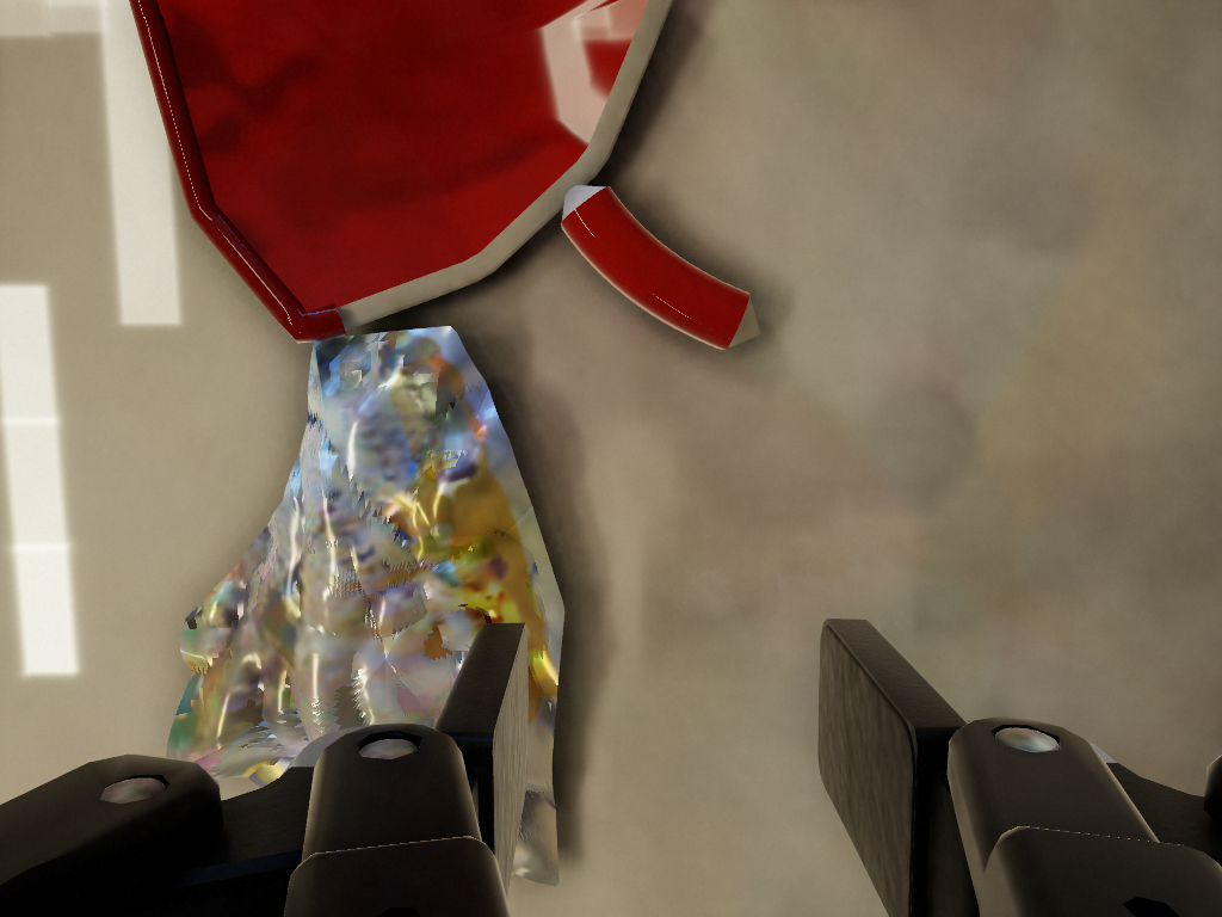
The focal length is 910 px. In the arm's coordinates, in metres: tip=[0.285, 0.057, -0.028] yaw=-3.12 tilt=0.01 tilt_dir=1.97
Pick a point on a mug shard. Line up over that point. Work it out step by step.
Mug shard: pixel (684, 297)
Spot straight below the gripper: (659, 623)
Gap right in the picture ≈ 0.002 m
Gap up in the picture ≈ 0.053 m
Picture right, in the arm's axes = (cos(yaw), sin(yaw)) = (cos(-3.12), sin(-3.12)) = (-1.000, -0.022)
Picture up, in the arm's axes = (-sin(yaw), cos(yaw)) = (0.022, -1.000)
Move = gap right · picture right + gap up · picture up = 0.002 · (-1.000, -0.022) + 0.053 · (0.022, -1.000) = (-0.001, -0.053) m
Goal = tip + move = (0.285, 0.057) + (-0.001, -0.053) = (0.284, 0.004) m
Distance to move = √((-0.001)² + (-0.053)²) = 0.053 m
Lined up to begin with (within 0.02 m)? 0.053 ≥ 0.02, so no
